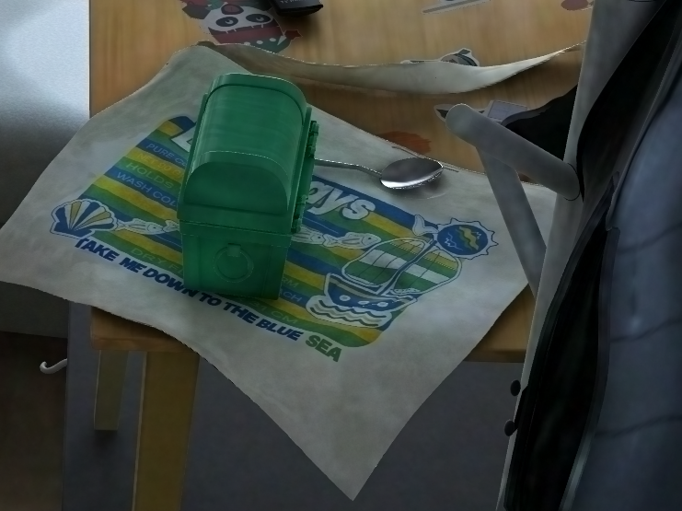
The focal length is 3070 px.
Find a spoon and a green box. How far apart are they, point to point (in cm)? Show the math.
Spoon: at (398, 174), depth ≈ 220.4 cm
Green box: at (261, 153), depth ≈ 203.9 cm
Offset across the image ≈ 9.5 cm
Depth offset = 220.4 - 203.9 = 16.5 cm
Total distance = √(offset across the image² + depth offset²) = √(9.5² + 16.5²) = 19.0 cm
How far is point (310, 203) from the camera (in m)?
2.171
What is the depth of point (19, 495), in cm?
336.1
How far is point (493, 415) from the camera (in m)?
2.851
